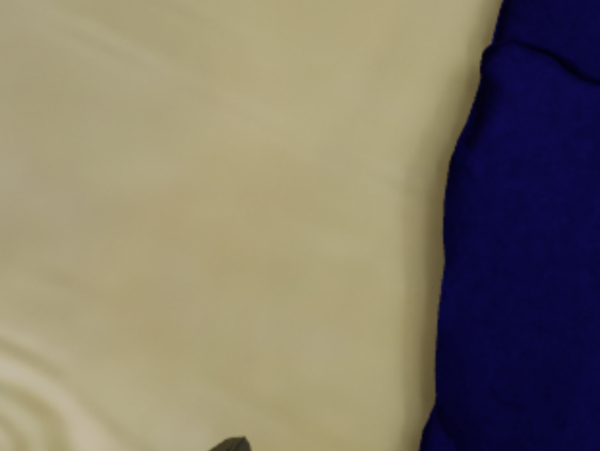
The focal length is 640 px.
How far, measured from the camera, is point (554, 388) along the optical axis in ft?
0.436

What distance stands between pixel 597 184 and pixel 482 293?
3.9cm

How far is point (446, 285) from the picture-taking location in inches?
5.69

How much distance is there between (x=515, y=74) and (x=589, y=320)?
64mm

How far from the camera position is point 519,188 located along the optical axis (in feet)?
0.483

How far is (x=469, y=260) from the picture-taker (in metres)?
0.145

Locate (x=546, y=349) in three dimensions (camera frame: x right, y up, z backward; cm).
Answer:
(5.6, -2.8, -13.6)

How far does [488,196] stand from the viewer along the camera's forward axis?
14.8cm

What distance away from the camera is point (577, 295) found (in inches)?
5.41

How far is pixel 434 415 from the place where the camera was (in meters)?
0.139

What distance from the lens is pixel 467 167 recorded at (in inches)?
5.92

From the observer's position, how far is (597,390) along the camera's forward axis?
131 millimetres

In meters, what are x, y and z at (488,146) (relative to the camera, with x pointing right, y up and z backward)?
(0.046, 0.020, -0.151)

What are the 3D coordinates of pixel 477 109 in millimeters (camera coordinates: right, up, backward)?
(44, 29, -153)
